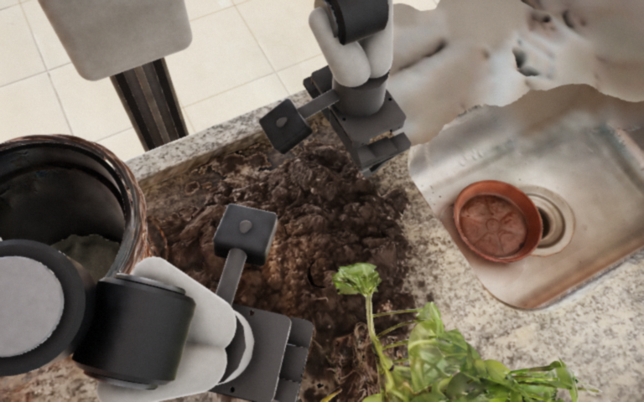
Q1. What's the 3D distance the soil clod at (365,237) to the green uprooted plant at (432,360)? Answer in centimeters. Tell me briefly.
A1. It comes to 23.6 centimetres.

Q2. what depth is the soil clod at (365,237) at
Answer in centimeters. Tell me briefly.
A2. Around 64.4 centimetres.

Q3. Depth to the reddish-brown saucer at (499,235), please. Answer in centimeters. Tell me briefly.
A3. Roughly 86.2 centimetres from the viewpoint.

Q4. Point (56,346) — depth? Answer in centimeters. Tell me briefly.
A4. The depth is 25.2 centimetres.

Q5. the depth at point (464,345)? Answer in centimeters. Tell me briefly.
A5. 43.0 centimetres.

